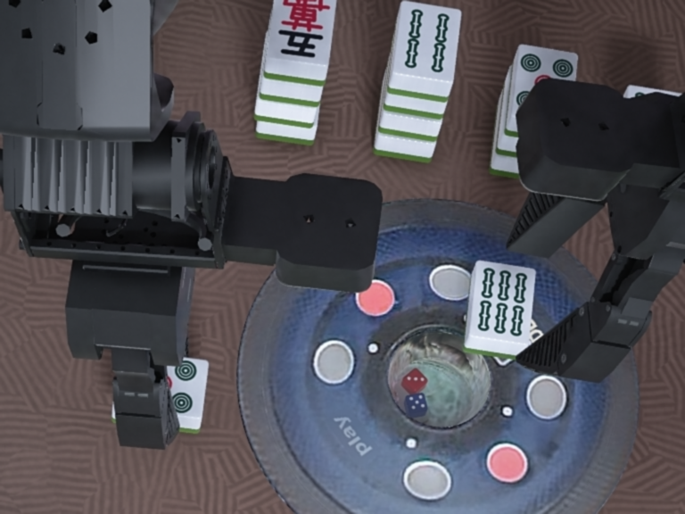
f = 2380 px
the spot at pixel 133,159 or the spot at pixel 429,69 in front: the spot at pixel 133,159
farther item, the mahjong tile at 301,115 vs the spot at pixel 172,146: the mahjong tile at 301,115
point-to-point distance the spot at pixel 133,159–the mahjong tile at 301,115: 339mm
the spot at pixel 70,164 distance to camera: 1077mm
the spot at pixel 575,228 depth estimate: 1313mm
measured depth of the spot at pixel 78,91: 1010mm
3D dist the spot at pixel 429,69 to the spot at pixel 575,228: 129mm
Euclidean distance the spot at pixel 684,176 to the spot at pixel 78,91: 301mm
